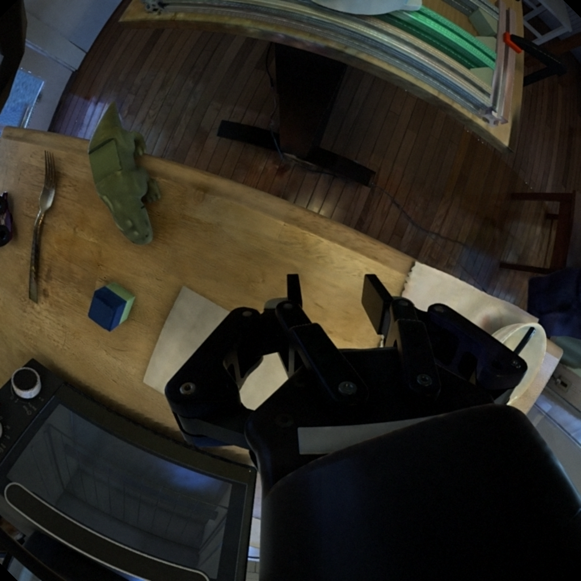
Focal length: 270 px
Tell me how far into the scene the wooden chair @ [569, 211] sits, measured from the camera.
72.5 centimetres.
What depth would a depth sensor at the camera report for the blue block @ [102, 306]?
22.4 centimetres.
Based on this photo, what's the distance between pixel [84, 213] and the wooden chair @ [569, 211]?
156.9 centimetres.
